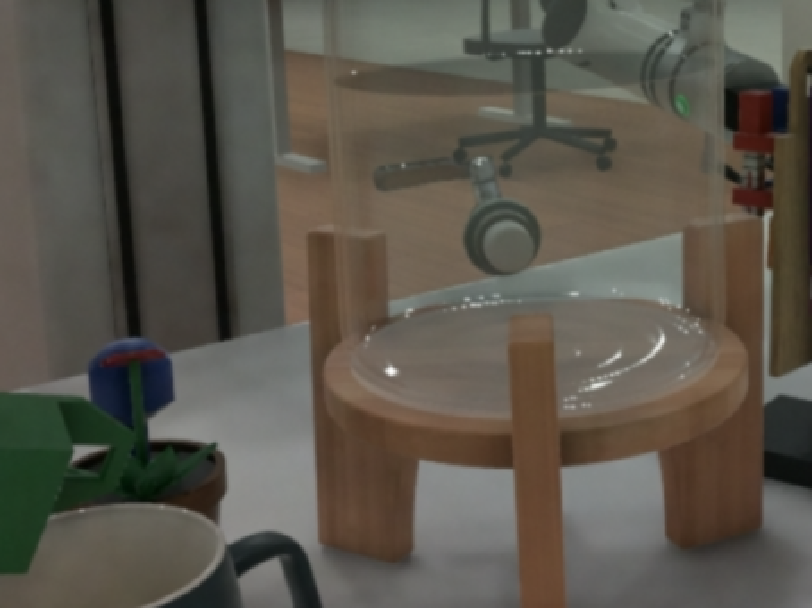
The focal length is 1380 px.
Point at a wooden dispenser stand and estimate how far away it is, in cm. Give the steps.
Pixel: (710, 471)
Edges: (315, 440), (763, 425)
Apparent span = √((763 - 315)² + (440 - 425)²) = 448 px
Actual span ≈ 19.3 cm
Depth = focal length × actual span / apparent span = 1380 × 19.3 / 448 = 59.5 cm
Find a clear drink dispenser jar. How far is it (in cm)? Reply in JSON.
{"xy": [560, 4], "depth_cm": 44.4}
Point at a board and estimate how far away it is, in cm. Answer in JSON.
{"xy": [789, 244], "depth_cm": 64.0}
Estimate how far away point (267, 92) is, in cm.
112.9
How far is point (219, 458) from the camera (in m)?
0.56
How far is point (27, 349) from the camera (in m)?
1.07
